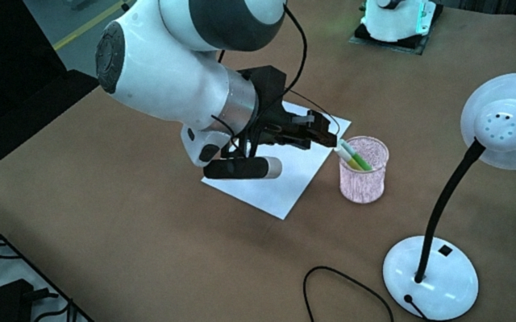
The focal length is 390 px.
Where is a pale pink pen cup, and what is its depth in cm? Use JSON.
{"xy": [352, 190], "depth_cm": 72.4}
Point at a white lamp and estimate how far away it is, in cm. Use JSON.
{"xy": [426, 282], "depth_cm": 58.8}
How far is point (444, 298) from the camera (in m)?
0.576
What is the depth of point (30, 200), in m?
0.902
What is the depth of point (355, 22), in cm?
116.1
